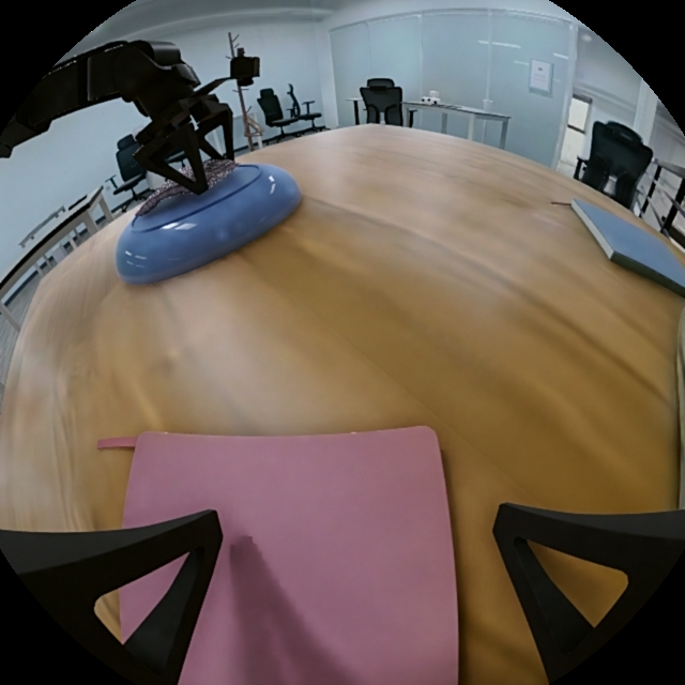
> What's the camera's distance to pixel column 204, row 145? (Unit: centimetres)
26.0 cm
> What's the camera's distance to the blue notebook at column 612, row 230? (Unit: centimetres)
20.2 cm
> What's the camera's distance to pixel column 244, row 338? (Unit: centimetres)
15.8 cm
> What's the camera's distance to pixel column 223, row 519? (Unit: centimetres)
8.5 cm
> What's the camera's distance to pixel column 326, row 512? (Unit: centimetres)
8.7 cm
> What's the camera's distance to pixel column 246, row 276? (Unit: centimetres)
19.7 cm
